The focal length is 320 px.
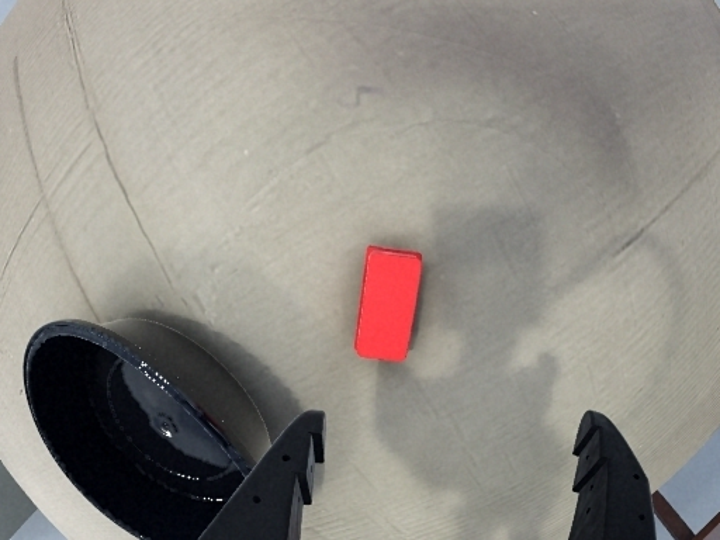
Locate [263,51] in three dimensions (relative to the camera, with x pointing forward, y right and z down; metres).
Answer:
(0.103, -0.038, -0.086)

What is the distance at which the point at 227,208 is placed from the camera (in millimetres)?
115

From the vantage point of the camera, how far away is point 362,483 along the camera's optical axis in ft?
0.458

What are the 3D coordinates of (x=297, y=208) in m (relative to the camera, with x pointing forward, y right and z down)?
(0.115, -0.023, -0.022)

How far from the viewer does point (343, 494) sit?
5.57 inches

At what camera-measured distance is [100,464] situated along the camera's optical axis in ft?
0.406

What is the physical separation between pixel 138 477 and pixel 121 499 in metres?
0.021

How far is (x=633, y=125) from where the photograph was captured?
0.102 meters

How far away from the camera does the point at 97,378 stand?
13.2cm

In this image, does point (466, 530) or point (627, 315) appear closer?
point (627, 315)

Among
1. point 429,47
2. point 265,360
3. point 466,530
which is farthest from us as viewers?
point 466,530

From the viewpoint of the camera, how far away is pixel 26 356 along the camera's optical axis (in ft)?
0.284

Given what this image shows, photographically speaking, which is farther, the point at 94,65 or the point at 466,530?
the point at 466,530

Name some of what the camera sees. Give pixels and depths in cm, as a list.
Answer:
- red block (391, 332): 10.7 cm

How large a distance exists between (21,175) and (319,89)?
7.56 inches

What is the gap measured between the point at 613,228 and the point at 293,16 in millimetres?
163

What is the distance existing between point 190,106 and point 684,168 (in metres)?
0.243

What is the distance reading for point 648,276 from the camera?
116 mm
